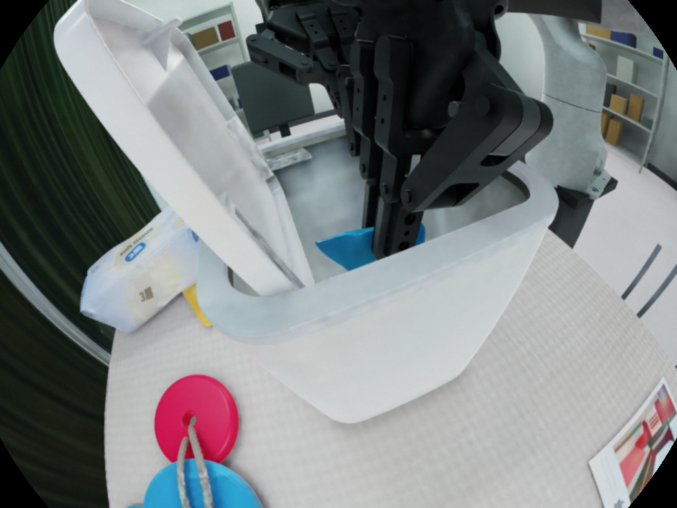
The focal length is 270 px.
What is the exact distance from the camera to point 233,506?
115 millimetres

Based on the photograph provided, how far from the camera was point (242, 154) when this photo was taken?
0.13 metres

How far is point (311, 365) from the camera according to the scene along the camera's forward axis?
7.6 centimetres

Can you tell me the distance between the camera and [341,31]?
0.488ft

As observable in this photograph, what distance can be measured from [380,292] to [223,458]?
20.9 centimetres

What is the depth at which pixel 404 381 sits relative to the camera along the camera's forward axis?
0.411 feet

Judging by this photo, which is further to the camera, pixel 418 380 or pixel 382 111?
pixel 418 380

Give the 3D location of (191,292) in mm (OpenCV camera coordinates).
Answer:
(-186, 49, 298)

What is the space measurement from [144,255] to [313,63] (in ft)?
0.87

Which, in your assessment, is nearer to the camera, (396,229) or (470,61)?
(470,61)

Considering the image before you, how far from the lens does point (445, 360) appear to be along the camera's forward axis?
126 millimetres

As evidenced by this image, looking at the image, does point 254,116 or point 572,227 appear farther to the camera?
point 254,116

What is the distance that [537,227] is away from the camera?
0.07 metres

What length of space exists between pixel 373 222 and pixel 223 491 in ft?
0.70

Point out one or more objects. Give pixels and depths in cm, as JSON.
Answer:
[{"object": "colourful discs", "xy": [205, 479], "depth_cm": 12.0}, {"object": "white bin", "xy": [208, 155], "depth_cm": 7.5}]

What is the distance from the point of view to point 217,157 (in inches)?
3.31

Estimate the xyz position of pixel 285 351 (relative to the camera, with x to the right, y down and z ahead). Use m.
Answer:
(-0.014, 0.026, 0.067)

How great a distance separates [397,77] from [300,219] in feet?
0.46
